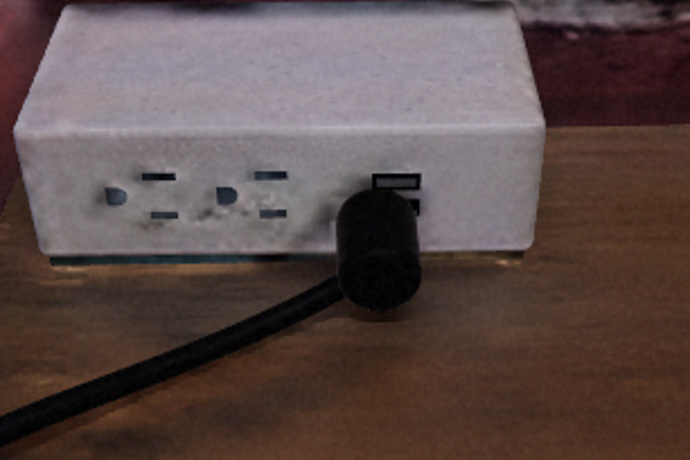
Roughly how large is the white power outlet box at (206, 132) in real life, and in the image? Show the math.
Real size ≈ 13.7 cm
Endpoints: (14, 135), (545, 127)
Size in the image = √((545 - 14)² + (135 - 127)²) = 531 px
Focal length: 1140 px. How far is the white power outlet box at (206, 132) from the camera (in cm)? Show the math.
Depth = focal length · real size / size in the image = 1140 · 13.7 / 531 = 29.4 cm
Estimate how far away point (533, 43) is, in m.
0.382
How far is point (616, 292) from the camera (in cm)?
31.4
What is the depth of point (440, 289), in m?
0.315
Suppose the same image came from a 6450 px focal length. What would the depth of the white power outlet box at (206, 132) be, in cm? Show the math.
Depth = focal length · real size / size in the image = 6450 · 13.7 / 531 = 166.4 cm
